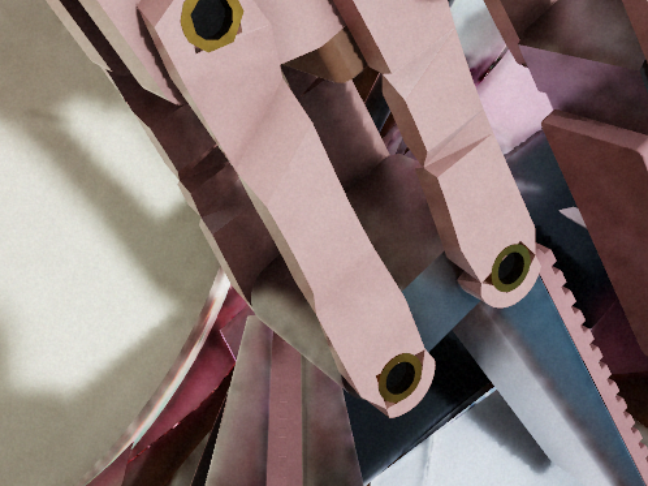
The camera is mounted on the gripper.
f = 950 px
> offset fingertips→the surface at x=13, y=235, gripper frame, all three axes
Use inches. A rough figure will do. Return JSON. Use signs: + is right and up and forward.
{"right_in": -2, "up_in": 0, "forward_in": 2}
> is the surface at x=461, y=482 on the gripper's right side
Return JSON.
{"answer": true}
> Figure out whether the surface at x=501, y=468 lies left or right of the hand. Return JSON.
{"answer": "right"}
